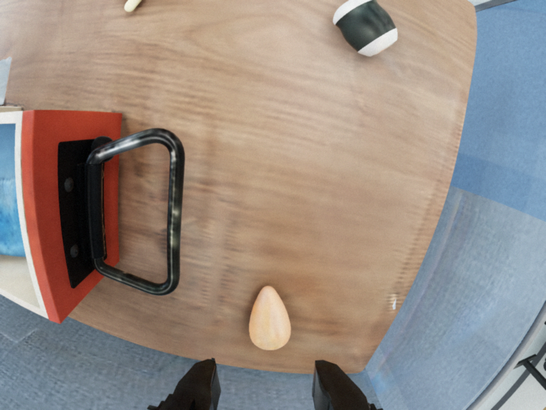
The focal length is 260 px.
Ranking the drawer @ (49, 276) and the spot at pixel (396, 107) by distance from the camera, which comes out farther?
the spot at pixel (396, 107)
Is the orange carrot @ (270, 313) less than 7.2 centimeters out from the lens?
no
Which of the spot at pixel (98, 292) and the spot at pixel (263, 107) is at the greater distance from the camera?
the spot at pixel (98, 292)
